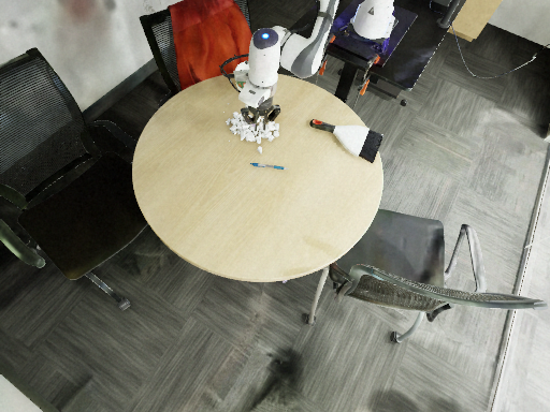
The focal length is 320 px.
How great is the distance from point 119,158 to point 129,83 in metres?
1.05

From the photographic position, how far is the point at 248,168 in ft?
3.85

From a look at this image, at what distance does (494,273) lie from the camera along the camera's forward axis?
1.85 m

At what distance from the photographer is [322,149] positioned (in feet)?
4.07

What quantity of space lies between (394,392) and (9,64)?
6.624ft

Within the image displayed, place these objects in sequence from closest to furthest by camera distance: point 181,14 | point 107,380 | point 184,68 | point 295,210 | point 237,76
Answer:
point 237,76 → point 295,210 → point 181,14 → point 184,68 → point 107,380

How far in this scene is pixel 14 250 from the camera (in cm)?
109.9

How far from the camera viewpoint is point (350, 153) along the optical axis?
4.078 feet

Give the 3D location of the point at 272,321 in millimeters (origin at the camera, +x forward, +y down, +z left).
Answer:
(1630, 584, 14)

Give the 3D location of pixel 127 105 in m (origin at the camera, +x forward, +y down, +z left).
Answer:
(2.204, -0.687, 1.011)

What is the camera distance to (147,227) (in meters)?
1.81

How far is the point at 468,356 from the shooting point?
1625 millimetres

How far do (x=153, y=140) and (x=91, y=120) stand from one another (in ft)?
3.99

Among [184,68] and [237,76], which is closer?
[237,76]

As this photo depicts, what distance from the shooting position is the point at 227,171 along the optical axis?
116.2cm

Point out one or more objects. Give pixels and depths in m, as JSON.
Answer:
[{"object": "utensil", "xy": [361, 144], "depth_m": 1.235}, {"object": "chair", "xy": [29, 84], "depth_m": 1.095}]

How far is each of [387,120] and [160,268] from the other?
1.82 metres

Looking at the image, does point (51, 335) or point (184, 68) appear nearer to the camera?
point (184, 68)
